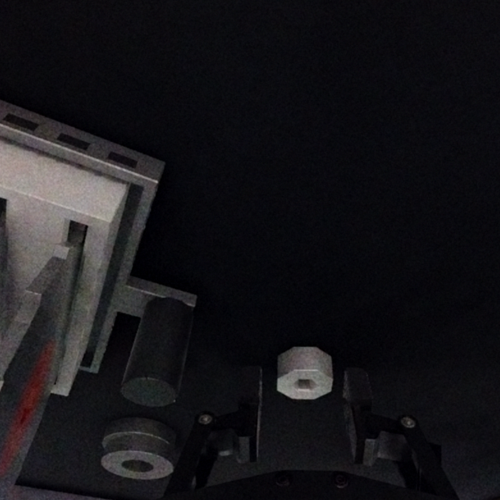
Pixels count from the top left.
| the spacer real width | 0.022 m |
| the spacer z distance from camera | 0.174 m |
